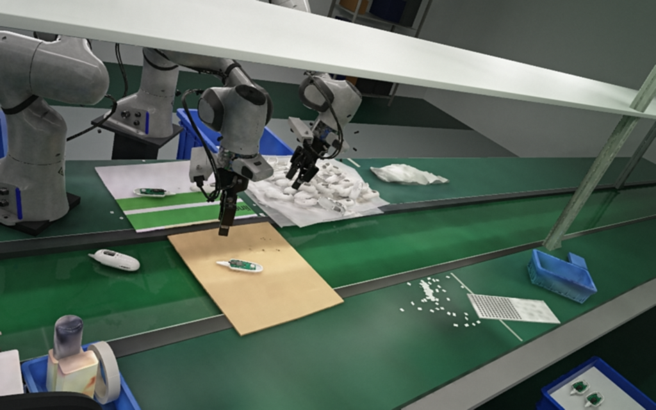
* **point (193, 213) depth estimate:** 4.4 ft.
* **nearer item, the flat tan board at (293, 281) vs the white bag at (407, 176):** The flat tan board.
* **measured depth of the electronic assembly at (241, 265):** 3.9 ft.
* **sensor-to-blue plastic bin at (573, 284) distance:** 5.2 ft.
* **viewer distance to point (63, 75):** 3.2 ft.
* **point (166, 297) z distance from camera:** 3.5 ft.
